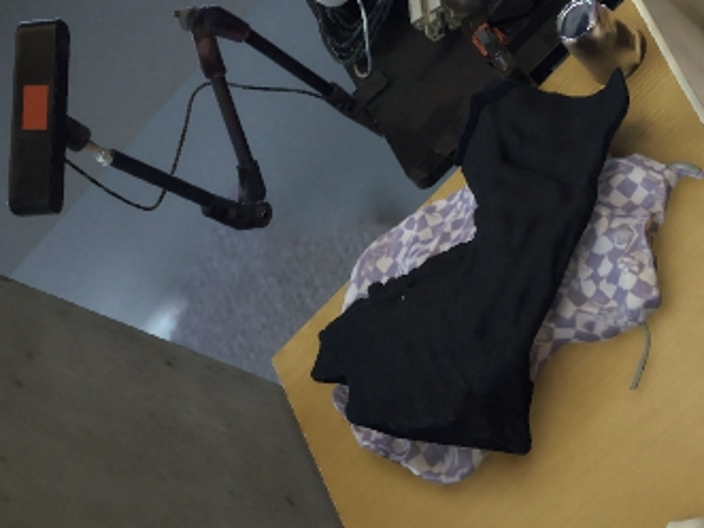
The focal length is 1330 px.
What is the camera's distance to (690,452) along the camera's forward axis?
1.040 m

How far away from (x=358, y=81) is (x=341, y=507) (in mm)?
487

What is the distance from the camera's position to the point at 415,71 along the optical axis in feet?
4.715

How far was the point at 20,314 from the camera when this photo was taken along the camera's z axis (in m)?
1.166

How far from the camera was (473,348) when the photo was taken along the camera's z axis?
1.116 meters

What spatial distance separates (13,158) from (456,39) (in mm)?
486

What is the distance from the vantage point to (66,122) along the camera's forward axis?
47.24 inches

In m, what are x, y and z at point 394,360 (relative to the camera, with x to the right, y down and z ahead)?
(0.038, 0.084, 1.166)

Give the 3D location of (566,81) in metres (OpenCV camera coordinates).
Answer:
(0.209, -0.178, 1.278)

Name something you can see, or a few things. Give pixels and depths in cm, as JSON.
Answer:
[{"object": "black shirt", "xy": [543, 160], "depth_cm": 115.8}]

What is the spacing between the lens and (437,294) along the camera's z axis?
116.2 centimetres

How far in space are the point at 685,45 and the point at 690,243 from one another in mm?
170

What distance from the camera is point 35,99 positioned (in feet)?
3.848

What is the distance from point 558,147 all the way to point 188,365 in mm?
416

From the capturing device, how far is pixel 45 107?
1.169 meters
